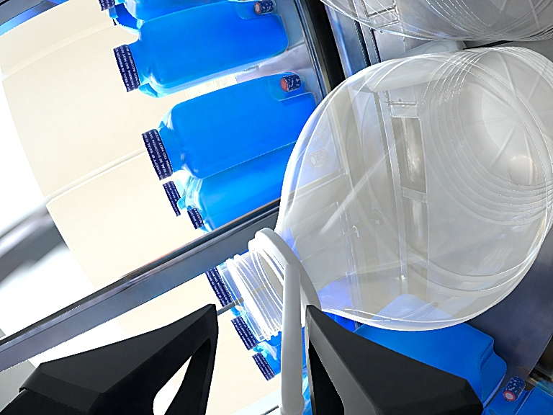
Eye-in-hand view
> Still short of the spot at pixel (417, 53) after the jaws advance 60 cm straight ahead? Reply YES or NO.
NO
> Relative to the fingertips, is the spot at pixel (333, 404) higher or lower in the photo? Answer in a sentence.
The spot at pixel (333, 404) is lower in the photo.
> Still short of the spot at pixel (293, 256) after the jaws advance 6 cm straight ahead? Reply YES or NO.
NO
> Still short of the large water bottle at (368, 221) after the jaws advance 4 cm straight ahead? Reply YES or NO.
NO
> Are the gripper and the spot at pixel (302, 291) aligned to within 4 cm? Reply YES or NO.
YES
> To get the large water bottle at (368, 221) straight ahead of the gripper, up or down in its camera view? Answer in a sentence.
The gripper, to aim squarely at the large water bottle at (368, 221), must move in the image up.
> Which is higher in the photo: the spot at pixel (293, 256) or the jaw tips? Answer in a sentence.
The spot at pixel (293, 256) is higher in the photo.
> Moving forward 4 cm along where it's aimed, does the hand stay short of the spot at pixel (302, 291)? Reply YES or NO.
NO
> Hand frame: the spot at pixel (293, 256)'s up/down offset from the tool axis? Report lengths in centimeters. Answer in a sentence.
Measured in the wrist cam image, the spot at pixel (293, 256)'s vertical distance from the end effector's aim line is 1.7 cm up.
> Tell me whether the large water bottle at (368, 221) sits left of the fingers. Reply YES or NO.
NO
